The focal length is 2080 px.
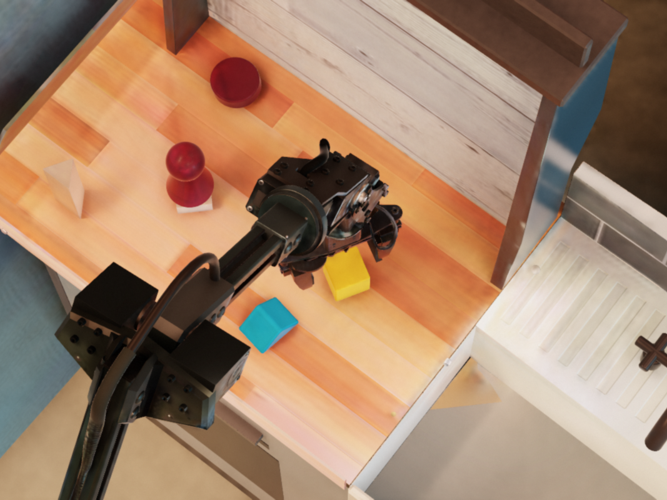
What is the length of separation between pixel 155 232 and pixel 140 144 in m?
0.078

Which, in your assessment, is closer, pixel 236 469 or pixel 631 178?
pixel 236 469

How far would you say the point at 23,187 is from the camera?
170.0cm

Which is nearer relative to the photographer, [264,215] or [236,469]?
[264,215]

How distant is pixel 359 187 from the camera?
4.781ft

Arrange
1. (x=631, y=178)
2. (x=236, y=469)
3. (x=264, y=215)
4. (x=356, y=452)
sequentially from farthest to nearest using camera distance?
(x=631, y=178) → (x=236, y=469) → (x=356, y=452) → (x=264, y=215)

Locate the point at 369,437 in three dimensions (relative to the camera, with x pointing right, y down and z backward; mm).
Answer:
(28, 147, -1632)

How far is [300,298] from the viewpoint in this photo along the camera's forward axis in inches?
65.71

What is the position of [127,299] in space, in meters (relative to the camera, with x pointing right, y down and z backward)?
(-0.125, 0.030, -1.259)

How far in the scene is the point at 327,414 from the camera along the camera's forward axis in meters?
1.638

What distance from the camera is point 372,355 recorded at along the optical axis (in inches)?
65.11

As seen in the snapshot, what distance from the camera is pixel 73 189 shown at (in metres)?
1.642

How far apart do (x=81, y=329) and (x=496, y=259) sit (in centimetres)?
51.6

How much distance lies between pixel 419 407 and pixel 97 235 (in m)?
0.295

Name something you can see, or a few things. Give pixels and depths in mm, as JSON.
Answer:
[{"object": "tall beige block", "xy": [72, 197], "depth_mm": 1640}, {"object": "blue block", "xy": [270, 329], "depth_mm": 1644}, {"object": "dark red pawn", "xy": [188, 192], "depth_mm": 1660}]

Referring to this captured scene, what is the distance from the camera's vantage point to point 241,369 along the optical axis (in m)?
1.269

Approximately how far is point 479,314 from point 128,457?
2.080ft

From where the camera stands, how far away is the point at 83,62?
173.5 cm
